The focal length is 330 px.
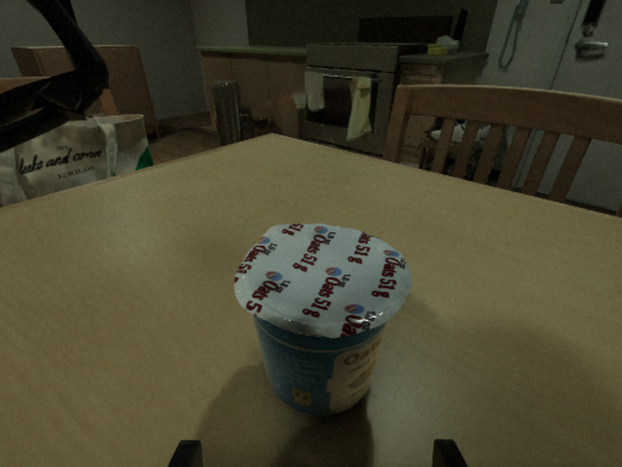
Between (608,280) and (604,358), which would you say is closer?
(604,358)

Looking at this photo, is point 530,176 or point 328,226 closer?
point 328,226

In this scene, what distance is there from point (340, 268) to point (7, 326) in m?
0.270

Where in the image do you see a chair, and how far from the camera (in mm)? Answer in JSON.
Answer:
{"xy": [516, 111], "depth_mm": 610}

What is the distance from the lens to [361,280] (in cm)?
17.9

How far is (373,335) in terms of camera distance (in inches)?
6.38

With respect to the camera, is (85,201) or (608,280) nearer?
(608,280)

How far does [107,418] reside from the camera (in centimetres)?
19.5

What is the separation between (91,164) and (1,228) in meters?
0.437

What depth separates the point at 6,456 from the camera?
0.584ft

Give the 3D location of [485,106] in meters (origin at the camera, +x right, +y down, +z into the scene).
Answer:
(0.342, -0.249, 0.639)

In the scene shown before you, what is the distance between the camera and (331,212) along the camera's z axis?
16.59 inches

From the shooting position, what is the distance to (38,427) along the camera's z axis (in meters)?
0.191

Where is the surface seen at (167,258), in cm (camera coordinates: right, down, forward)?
(-14.8, 2.6, 33.5)

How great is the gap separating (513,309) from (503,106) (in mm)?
504

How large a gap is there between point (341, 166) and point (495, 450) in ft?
1.501

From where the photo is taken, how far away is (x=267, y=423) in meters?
0.193

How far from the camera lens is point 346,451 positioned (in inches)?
7.08
